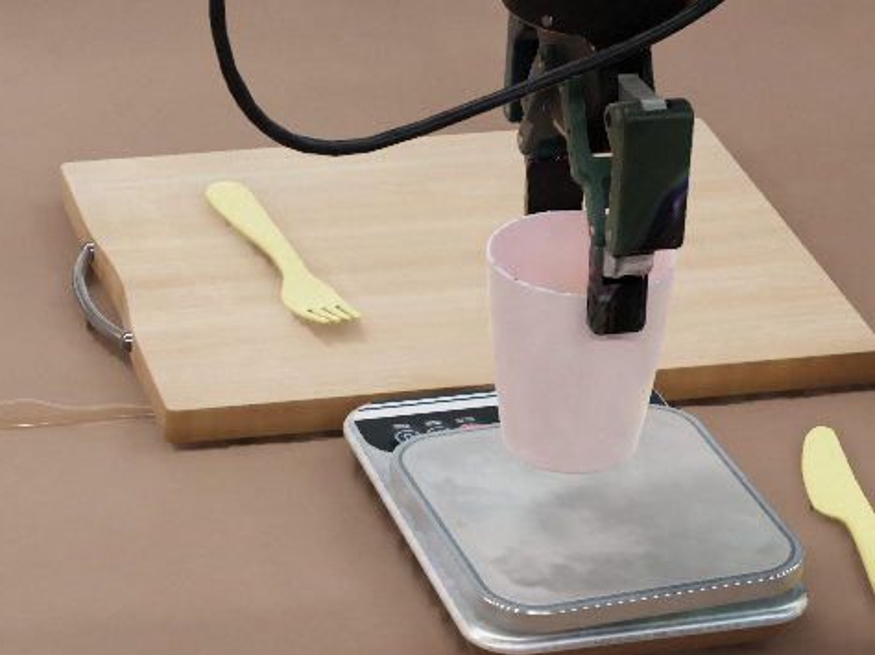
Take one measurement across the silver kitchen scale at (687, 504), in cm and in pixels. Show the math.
Physical size ≈ 14.9 cm
Opposite edges: (406, 539), (765, 500)
Size in pixels = √((765 − 406)² + (539 − 500)²) = 361 px
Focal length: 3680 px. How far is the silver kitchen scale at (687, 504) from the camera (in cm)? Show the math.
Depth = focal length × physical size / size in pixels = 3680 × 14.9 / 361 = 151.9 cm
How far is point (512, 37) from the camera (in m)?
1.466
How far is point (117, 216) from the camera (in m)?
1.764
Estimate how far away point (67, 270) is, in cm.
175.4
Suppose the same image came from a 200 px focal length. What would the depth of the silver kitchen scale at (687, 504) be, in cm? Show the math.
Depth = focal length × physical size / size in pixels = 200 × 14.9 / 361 = 8.3 cm
